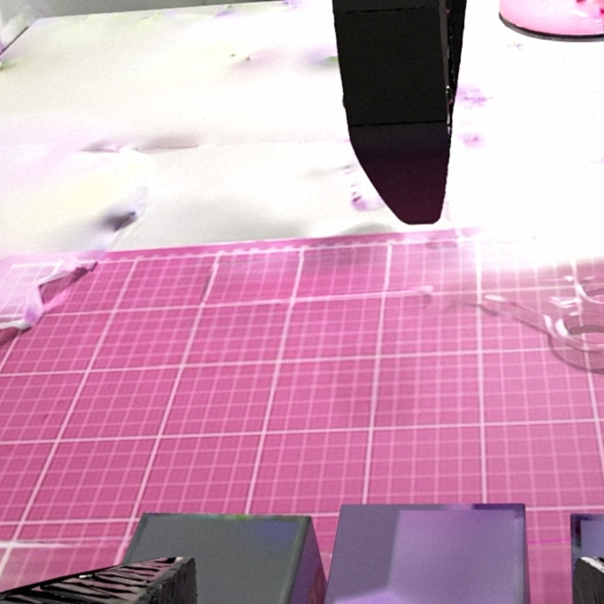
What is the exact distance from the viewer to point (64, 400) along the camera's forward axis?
52.7cm

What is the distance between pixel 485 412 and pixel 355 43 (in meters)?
0.25

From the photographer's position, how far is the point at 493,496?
1.416ft

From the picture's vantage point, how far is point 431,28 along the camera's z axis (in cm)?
25.2

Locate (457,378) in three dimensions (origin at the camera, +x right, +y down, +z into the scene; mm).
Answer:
(73, 36, 493)

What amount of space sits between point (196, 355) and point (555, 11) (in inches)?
16.65

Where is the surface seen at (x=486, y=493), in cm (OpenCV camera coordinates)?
(7.6, 7.9, 43.3)

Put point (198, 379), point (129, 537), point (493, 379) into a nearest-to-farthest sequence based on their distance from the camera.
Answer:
point (129, 537) → point (493, 379) → point (198, 379)

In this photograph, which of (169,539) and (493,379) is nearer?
(169,539)

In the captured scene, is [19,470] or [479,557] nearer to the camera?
[479,557]

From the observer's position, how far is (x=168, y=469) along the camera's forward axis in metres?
0.48

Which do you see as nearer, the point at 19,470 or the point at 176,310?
the point at 19,470

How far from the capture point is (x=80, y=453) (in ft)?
1.62

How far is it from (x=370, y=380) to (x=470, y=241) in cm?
12.4

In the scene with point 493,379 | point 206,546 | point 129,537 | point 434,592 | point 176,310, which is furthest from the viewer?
point 176,310

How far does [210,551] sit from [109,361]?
8.45 inches

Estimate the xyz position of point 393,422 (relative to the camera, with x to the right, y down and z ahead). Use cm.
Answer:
(4.1, 5.4, 47.6)

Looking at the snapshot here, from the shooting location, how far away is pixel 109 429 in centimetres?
50.4

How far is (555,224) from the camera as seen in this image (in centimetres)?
58.2

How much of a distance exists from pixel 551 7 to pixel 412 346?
385 millimetres

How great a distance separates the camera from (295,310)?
21.88 inches

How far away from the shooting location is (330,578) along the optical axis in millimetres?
328

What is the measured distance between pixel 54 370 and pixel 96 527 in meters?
0.12
